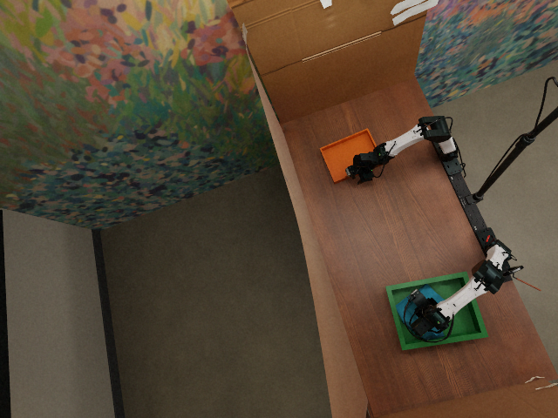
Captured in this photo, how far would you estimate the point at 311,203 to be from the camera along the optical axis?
6.001 ft

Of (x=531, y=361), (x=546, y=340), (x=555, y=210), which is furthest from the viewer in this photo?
(x=555, y=210)

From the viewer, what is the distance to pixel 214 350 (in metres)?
2.486

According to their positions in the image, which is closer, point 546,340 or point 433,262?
point 433,262

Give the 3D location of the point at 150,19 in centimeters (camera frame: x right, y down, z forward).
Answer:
(-47.4, -69.9, 123.2)

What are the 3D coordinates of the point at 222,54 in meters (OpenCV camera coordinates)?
(-0.250, -0.688, 1.484)

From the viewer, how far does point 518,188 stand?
2304 mm

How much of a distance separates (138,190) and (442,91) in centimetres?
230.6

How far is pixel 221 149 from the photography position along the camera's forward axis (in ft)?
7.353

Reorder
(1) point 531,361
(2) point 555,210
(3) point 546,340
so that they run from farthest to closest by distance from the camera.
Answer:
(2) point 555,210
(3) point 546,340
(1) point 531,361

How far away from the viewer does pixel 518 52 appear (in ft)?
7.158

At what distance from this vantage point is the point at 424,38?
177.9cm

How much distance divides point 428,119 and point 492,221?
1354mm

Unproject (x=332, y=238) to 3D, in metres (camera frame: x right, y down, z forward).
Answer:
(0.282, 0.154, 1.759)

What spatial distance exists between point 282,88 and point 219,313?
1.715 meters

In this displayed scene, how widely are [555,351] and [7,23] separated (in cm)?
312.6

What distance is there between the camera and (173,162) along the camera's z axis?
222.1cm

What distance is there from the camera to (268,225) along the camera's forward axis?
262.9 cm

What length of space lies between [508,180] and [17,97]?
2860mm

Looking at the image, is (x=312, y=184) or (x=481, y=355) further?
(x=312, y=184)

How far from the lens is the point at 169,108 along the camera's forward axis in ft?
5.625

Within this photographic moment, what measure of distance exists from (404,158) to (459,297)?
0.811m

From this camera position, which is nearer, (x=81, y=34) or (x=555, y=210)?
(x=81, y=34)
